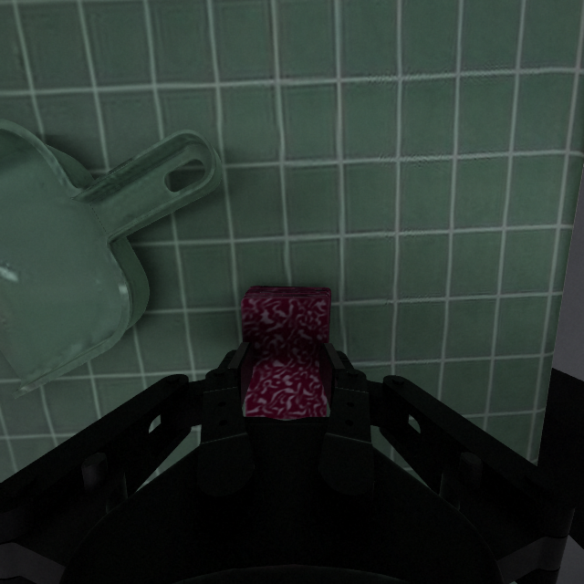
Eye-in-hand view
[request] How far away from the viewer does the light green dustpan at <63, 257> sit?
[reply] Approx. 160 mm
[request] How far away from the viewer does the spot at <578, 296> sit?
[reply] Approx. 906 mm
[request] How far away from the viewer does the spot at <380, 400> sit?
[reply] Approx. 100 mm
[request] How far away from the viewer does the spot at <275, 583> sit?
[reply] Approx. 21 mm
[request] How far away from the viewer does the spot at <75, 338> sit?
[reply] Approx. 169 mm
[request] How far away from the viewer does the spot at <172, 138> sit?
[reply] Approx. 115 mm
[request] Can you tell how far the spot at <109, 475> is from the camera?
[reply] Approx. 65 mm
